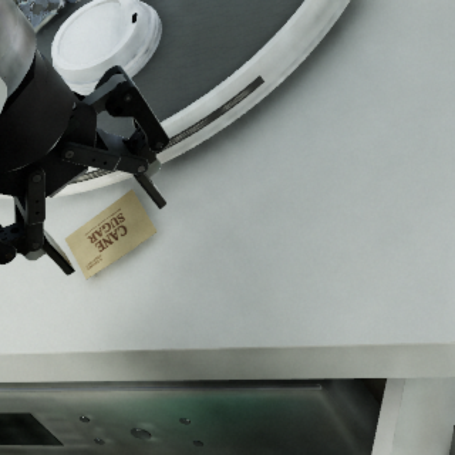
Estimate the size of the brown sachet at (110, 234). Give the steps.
Actual size: about 6.0 cm
Edge pixels: (75, 259), (144, 210)
Size in pixels = sqrt((144 - 75)^2 + (259 - 210)^2) = 85 px
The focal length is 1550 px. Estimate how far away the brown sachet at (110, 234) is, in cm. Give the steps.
Distance from the camera = focal length * actual size / size in pixels = 1550 * 6.0 / 85 = 109.4 cm
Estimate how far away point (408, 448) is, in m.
0.983
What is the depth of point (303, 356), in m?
0.965
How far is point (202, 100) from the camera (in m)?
1.084
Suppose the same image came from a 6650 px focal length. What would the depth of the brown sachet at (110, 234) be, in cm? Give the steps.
Distance from the camera = focal length * actual size / size in pixels = 6650 * 6.0 / 85 = 469.4 cm
